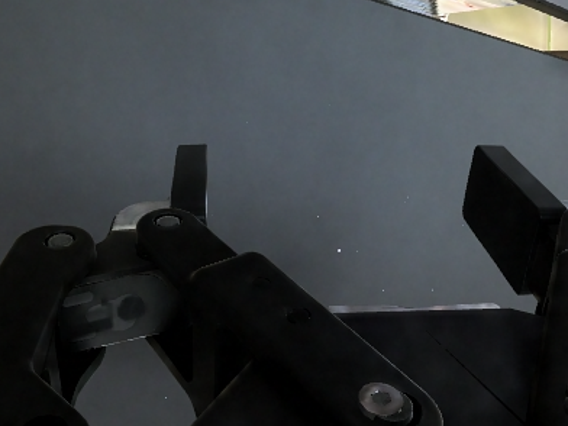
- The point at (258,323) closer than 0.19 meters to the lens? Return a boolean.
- True
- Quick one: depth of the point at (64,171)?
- 53 centimeters
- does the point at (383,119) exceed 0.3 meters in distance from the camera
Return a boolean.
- True
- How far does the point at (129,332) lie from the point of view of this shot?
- 12 centimeters
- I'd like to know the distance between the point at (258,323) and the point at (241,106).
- 45 centimeters
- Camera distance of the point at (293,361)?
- 8 centimeters
